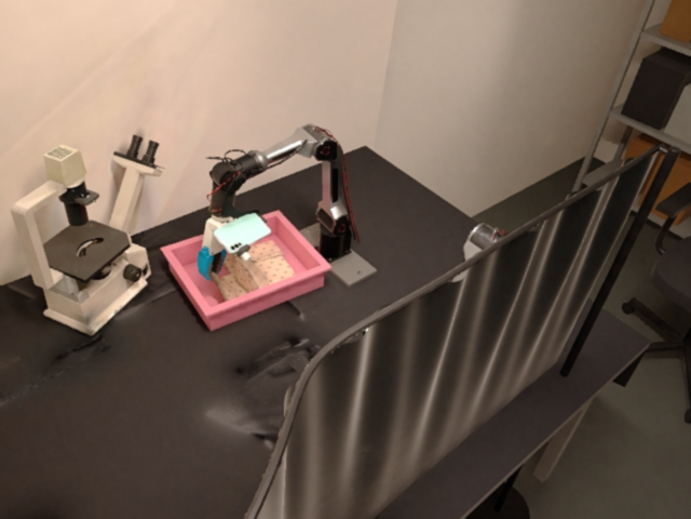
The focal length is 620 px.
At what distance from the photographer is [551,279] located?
3.958 feet

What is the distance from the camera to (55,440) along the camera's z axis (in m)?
1.345

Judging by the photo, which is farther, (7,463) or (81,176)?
(81,176)

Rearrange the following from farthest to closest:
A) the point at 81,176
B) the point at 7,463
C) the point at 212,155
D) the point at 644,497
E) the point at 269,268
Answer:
the point at 644,497 > the point at 212,155 > the point at 269,268 > the point at 81,176 > the point at 7,463

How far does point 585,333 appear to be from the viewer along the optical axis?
149.2 cm

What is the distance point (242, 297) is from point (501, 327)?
0.735 m

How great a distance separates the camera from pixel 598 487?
7.171 ft

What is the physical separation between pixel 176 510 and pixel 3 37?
1063 mm

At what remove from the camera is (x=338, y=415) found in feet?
2.848

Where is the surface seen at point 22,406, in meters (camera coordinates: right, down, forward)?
(-0.731, 0.331, 1.402)

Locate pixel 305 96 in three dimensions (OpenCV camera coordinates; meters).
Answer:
(-0.132, -0.530, 2.024)

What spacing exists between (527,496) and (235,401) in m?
1.212

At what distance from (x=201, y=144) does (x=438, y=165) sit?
130.8cm

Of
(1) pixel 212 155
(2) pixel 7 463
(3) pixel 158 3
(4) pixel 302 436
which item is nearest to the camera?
(4) pixel 302 436

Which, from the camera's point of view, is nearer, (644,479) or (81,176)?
(81,176)

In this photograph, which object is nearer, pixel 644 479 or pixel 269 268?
pixel 269 268

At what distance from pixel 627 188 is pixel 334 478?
0.788m

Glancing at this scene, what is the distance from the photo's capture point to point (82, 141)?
62.61 inches

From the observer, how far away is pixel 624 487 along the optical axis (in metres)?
2.194

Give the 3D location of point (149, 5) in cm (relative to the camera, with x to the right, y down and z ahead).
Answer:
(-47.5, -61.4, 150.4)

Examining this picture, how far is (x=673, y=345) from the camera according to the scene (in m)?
2.572

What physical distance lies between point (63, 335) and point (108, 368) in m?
0.168

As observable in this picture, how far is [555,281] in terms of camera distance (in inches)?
47.77
